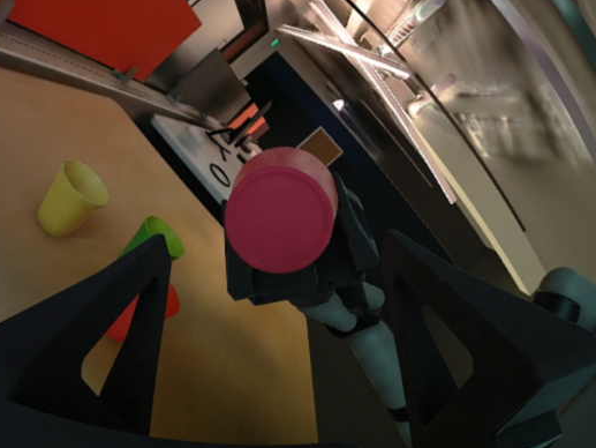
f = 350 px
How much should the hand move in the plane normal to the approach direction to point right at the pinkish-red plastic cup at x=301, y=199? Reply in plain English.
To line the gripper up with the pinkish-red plastic cup at x=301, y=199 in its own frame, it should move 1.2 centimetres to the right and 1.5 centimetres down.
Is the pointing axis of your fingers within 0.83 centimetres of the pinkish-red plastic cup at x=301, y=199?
No.
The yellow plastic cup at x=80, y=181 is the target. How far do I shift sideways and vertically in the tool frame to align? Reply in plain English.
Aligning the claw with the yellow plastic cup at x=80, y=181 in gripper coordinates takes 26.5 centimetres to the left and 14.0 centimetres down.
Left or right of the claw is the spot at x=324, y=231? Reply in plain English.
Relative to my fingers, the spot at x=324, y=231 is on my right.
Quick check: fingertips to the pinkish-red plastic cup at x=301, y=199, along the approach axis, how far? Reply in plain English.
Only counting the approach direction, the pinkish-red plastic cup at x=301, y=199 is forward of the fingertip plane by 5.1 centimetres.
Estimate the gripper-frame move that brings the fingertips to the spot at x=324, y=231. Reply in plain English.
The fingertips will meet the spot at x=324, y=231 after a gripper-frame move of 2.4 centimetres to the right, 2.8 centimetres down and 4.3 centimetres forward.
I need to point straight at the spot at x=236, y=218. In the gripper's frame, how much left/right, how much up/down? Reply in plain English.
The alignment correction needed for the spot at x=236, y=218 in the tool frame is 1.9 centimetres to the left and 2.4 centimetres down.
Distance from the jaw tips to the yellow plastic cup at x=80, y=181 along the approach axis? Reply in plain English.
Along the gripper's pointing direction, the yellow plastic cup at x=80, y=181 lies ahead of the fingertips by 27.8 centimetres.
